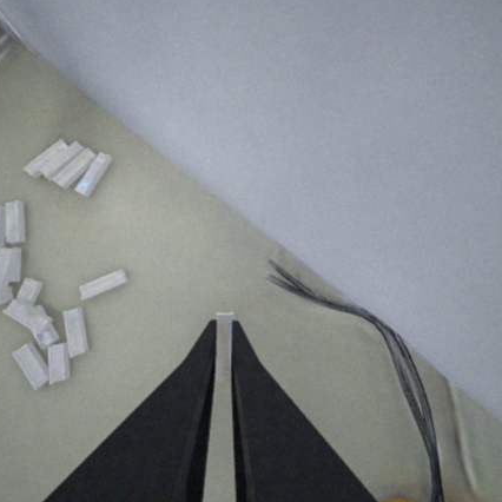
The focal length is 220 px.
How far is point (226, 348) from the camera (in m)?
0.103
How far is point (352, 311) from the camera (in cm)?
13.5
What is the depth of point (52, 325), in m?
0.132
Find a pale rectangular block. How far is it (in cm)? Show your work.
Pixel: (50, 154)
Endpoints: (29, 173), (65, 144)
Span in the image = sqrt((65 - 29)^2 + (173 - 144)^2) = 46 px
True span: about 3.0 cm
Depth = focal length * true span / span in the image = 220 * 3.0 / 46 = 14.3 cm
